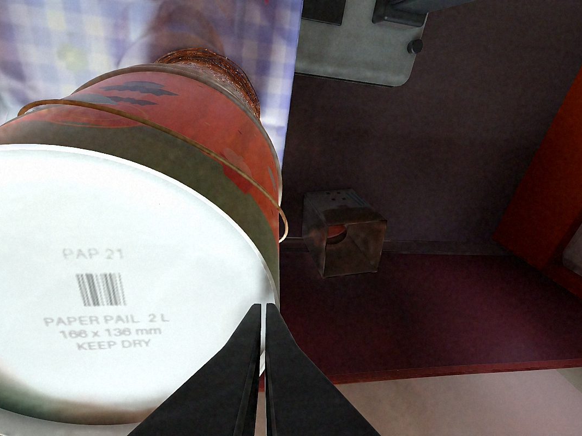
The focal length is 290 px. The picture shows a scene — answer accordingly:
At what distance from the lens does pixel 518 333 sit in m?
1.117

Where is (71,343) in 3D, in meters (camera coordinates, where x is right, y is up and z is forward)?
(-0.082, -0.047, 0.105)

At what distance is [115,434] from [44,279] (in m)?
0.084

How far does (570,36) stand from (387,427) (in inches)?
65.32

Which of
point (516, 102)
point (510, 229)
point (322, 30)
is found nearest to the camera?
point (322, 30)

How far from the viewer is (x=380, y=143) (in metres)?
1.309

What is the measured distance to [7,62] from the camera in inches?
14.21

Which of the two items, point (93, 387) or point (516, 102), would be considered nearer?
point (93, 387)

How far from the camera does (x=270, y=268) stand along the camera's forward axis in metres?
0.099

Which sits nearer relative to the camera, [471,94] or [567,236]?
[471,94]

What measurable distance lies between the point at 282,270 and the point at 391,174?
682 mm

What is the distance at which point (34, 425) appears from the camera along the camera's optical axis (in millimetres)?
117

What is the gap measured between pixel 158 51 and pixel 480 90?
1379 millimetres

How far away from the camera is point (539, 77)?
4.340 ft

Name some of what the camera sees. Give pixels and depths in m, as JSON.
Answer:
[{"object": "dark grey box", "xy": [364, 222], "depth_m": 1.087}]

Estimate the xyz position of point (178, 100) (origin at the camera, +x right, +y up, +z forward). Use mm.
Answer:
(-52, 54, 132)

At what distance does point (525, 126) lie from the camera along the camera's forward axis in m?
1.423

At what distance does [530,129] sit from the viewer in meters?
1.438
